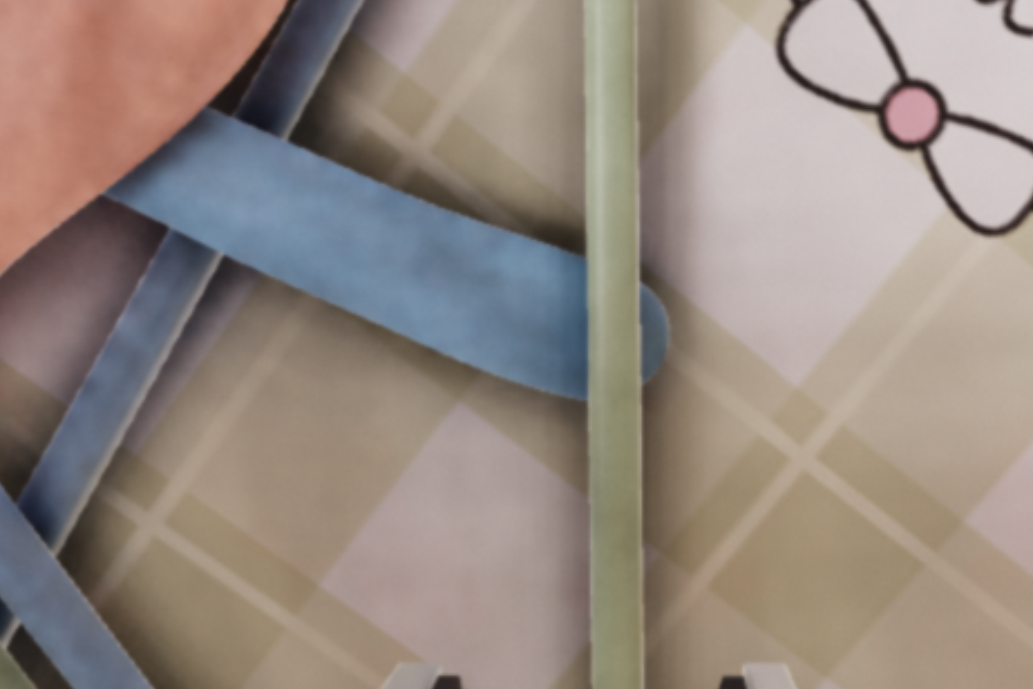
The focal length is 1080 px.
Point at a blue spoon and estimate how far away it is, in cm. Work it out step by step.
Pixel: (282, 222)
Edges: (340, 306), (388, 185)
Span in pixels = √((388 - 340)² + (306 - 185)²) = 130 px
Actual span ≈ 1.6 cm
Depth = focal length × actual span / span in pixels = 1080 × 1.6 / 130 = 13.3 cm
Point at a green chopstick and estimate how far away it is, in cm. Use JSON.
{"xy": [607, 343], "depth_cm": 12.9}
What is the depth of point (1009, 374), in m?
0.146
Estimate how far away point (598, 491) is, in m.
0.135
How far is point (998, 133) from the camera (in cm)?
14.0
